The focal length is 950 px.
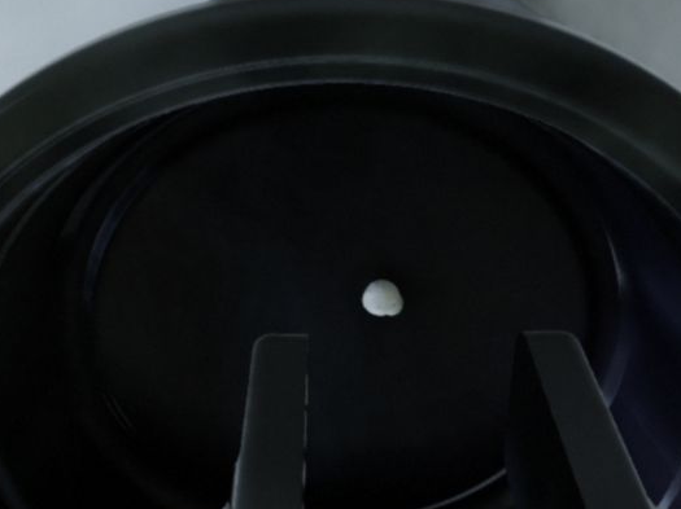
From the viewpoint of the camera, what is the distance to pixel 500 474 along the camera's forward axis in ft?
0.775

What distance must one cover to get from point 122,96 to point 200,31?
0.60 inches

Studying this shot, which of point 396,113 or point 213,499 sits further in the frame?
point 213,499

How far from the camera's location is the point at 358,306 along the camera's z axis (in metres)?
0.211

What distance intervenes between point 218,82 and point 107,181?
0.068 metres

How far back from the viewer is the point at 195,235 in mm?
202

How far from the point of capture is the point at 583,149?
0.532 feet

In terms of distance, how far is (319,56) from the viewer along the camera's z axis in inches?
5.26

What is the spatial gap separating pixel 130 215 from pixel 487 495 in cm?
11.5

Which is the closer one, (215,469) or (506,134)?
(506,134)

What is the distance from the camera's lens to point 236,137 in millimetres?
191

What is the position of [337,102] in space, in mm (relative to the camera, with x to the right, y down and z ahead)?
(-1, -30, 188)

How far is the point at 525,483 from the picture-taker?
110 millimetres

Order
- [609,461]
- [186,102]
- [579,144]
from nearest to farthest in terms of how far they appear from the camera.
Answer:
1. [609,461]
2. [186,102]
3. [579,144]

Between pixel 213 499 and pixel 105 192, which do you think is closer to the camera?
pixel 105 192

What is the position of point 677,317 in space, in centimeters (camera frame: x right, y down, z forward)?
(6.7, 1.3, 18.9)

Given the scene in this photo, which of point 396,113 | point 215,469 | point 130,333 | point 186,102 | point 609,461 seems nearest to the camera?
point 609,461

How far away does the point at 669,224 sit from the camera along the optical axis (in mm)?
165

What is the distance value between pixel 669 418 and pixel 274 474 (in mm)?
135

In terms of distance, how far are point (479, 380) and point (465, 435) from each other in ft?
0.055

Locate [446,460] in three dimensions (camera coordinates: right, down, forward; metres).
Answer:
(0.026, 0.051, 0.233)

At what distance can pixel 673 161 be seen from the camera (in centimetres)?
14.2
